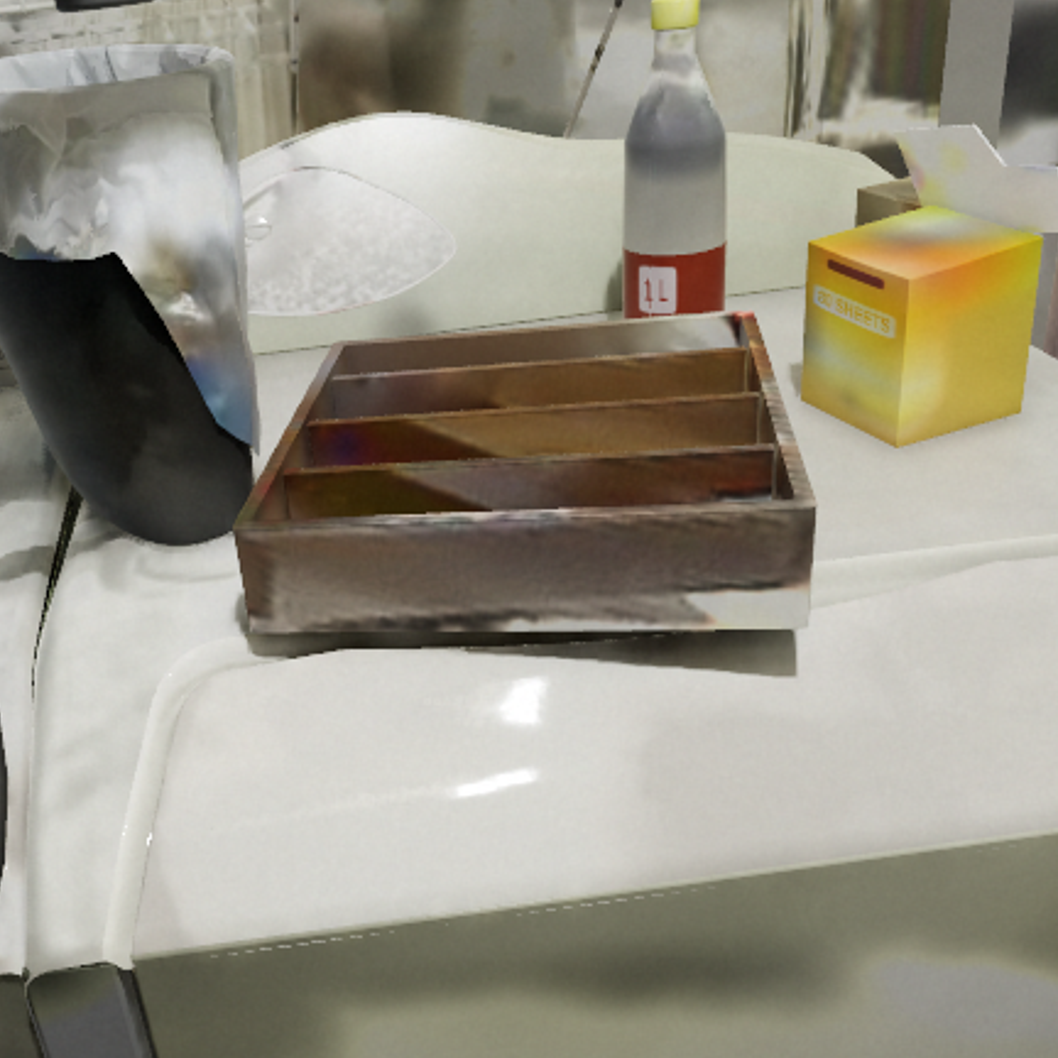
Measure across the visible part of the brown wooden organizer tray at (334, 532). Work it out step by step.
True size ≈ 27.7 cm
Opposite edges: (260, 475), (805, 469)
Size in the image = √((805 - 260)² + (475 - 469)²) = 545 px
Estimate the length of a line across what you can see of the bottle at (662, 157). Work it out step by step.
True size ≈ 6.9 cm
Opposite edges: (624, 157), (726, 157)
Size in the image = 726 - 624 = 102 px
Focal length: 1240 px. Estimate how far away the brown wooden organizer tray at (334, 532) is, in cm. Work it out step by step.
Distance from the camera = focal length · true size / size in the image = 1240 · 27.7 / 545 = 63.0 cm
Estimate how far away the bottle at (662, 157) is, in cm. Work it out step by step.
Distance from the camera = focal length · true size / size in the image = 1240 · 6.9 / 102 = 83.9 cm
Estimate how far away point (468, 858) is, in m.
0.581
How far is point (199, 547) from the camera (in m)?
0.730
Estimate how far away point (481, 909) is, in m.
0.574
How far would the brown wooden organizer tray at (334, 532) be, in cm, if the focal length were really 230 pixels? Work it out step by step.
Distance from the camera = focal length · true size / size in the image = 230 · 27.7 / 545 = 11.7 cm
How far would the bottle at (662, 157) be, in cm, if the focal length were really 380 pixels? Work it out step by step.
Distance from the camera = focal length · true size / size in the image = 380 · 6.9 / 102 = 25.7 cm
